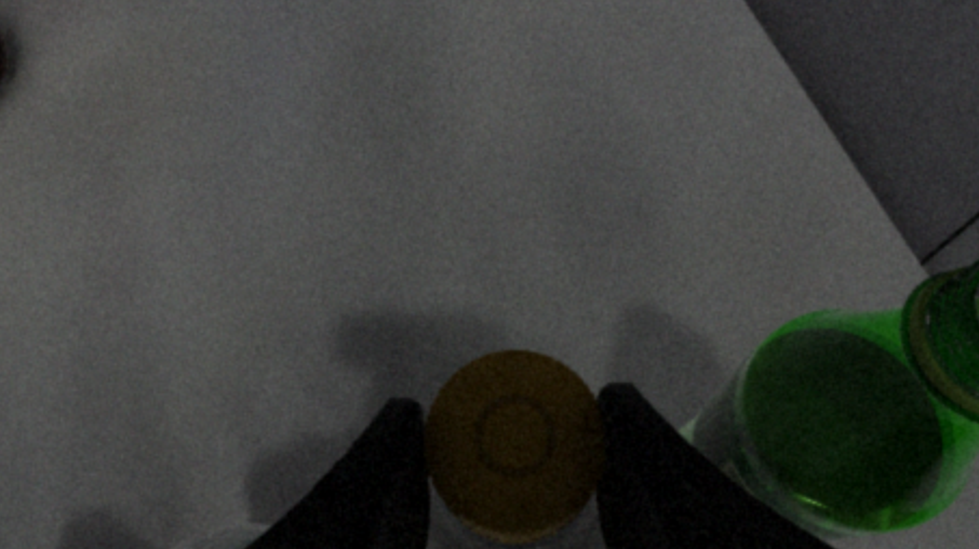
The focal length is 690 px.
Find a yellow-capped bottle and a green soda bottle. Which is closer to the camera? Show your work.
Yellow-capped bottle: at (498, 431), depth: about 11.2 cm
Green soda bottle: at (932, 405), depth: about 13.9 cm
Compare the depths: 11.2 < 13.9
Closer to the camera: yellow-capped bottle
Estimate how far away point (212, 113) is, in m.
0.441
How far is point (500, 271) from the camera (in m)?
0.391
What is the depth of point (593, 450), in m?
0.110
